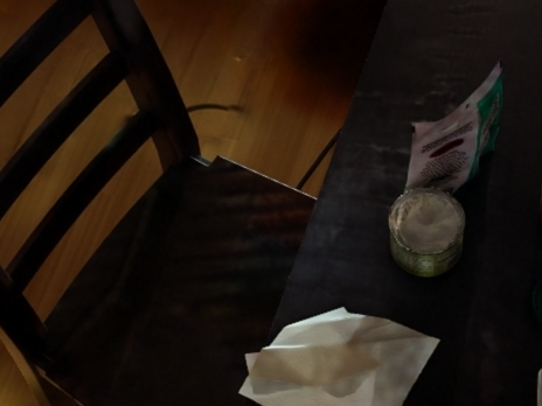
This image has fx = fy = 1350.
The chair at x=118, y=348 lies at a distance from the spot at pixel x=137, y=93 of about 0.35 metres.
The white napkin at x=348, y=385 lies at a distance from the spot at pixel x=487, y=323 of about 0.17 metres.
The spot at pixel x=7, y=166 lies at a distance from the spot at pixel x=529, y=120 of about 0.65 metres.
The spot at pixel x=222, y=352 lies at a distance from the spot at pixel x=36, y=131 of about 0.39 metres.
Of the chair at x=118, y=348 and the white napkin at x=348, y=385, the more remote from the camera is the chair.
